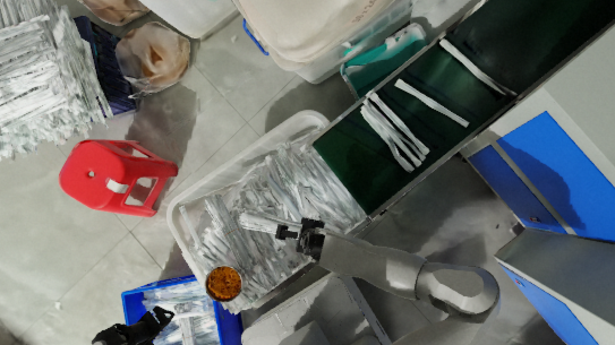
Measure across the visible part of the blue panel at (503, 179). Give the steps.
True size ≈ 37.2 cm
Opposite edges: (479, 151), (547, 230)
Apparent size = √((547 - 479)² + (230 - 151)²) = 104 px
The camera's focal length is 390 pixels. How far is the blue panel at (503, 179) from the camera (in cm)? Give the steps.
Depth = focal length · true size / apparent size = 390 · 37.2 / 104 = 139.5 cm
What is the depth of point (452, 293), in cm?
80.2
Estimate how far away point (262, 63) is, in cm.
189.4
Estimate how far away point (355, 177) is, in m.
1.360
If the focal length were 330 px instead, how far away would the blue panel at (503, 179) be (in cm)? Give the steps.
Depth = focal length · true size / apparent size = 330 · 37.2 / 104 = 118.0 cm
